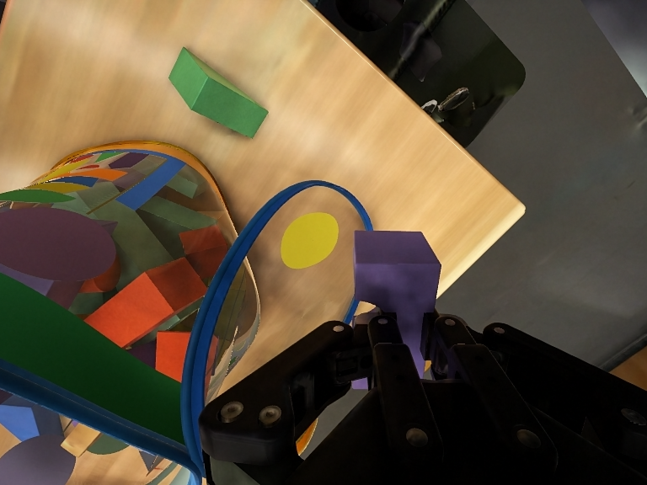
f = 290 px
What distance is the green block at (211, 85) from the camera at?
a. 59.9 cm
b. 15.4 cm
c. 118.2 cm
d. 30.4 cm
d
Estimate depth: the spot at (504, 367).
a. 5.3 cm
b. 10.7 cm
b
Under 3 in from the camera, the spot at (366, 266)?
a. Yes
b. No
b
